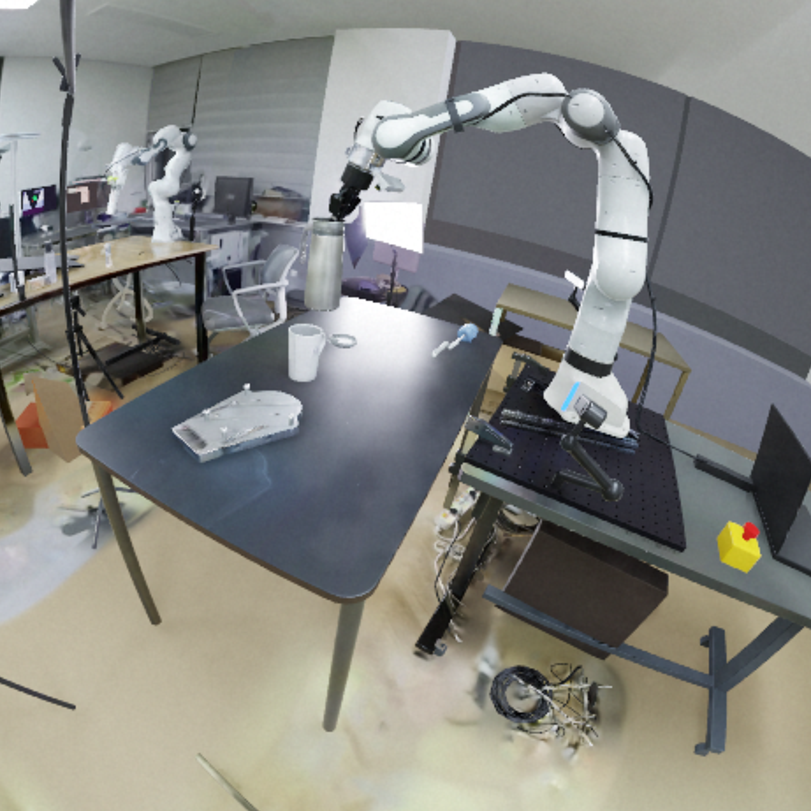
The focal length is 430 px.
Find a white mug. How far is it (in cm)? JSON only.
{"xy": [299, 361], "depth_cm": 102.3}
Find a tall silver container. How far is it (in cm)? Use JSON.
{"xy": [322, 243], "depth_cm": 95.5}
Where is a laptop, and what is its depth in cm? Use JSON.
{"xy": [781, 474], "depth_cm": 67.3}
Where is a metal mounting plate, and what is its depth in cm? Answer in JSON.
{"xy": [236, 430], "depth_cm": 80.7}
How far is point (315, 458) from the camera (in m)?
0.804
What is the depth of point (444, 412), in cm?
102.2
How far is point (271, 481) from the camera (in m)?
0.730
